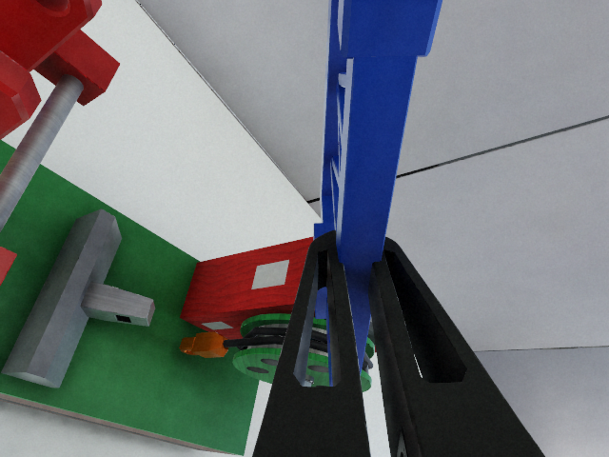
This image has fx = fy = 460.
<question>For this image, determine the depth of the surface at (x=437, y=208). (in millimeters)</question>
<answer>508 millimeters.</answer>
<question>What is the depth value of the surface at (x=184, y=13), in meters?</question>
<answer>0.403 meters.</answer>
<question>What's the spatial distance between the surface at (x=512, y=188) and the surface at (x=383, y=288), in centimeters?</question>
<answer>41.2 centimeters.</answer>
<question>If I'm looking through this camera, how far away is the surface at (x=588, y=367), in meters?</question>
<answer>0.690 meters.</answer>
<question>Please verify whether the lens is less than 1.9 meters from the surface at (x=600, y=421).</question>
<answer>Yes.</answer>
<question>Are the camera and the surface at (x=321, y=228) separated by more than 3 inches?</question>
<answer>Yes.</answer>
